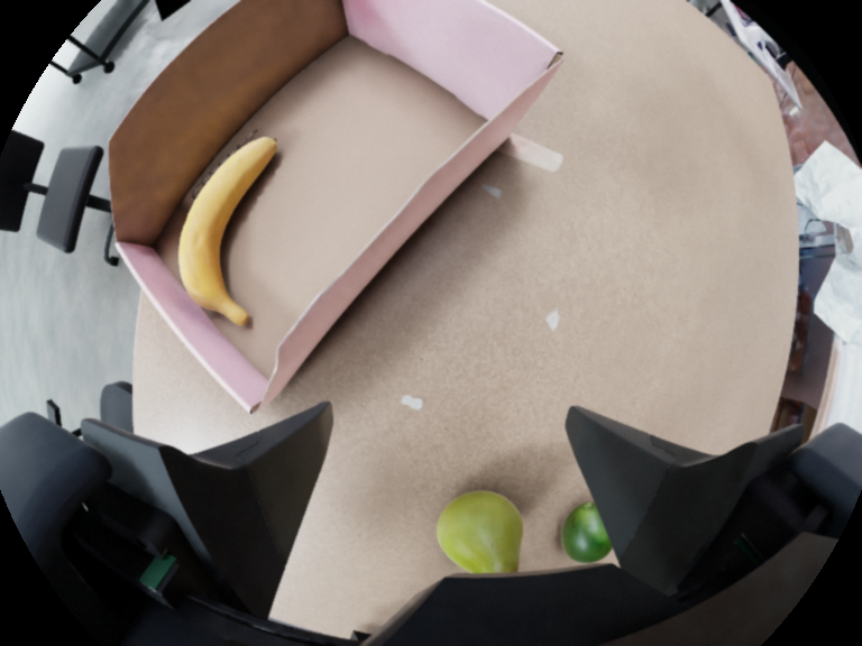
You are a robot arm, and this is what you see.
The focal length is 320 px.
Prompt: which way to nudge the arm for the green pear, left or right
A. left B. right
Response: B

Prompt: which way to nudge the arm for the yellow banana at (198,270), left or right
A. right B. left
Response: B

Prompt: which way to nudge the arm for the surface at (326,399), left or right
A. right B. left
Response: B

Prompt: which way to nudge the arm for the surface at (237,109), left or right
A. left B. right
Response: A

Prompt: which way to nudge the arm for the surface at (313,510), left or right
A. left B. right
Response: A

Prompt: Figure out if the end effector must move up or down in its own image frame to point at the green pear.
A. down B. up
Response: A

Prompt: From the tips of the fingers, how far forward along the approach axis is the green pear?
A. 7.8 centimetres B. 3.6 centimetres
Response: A

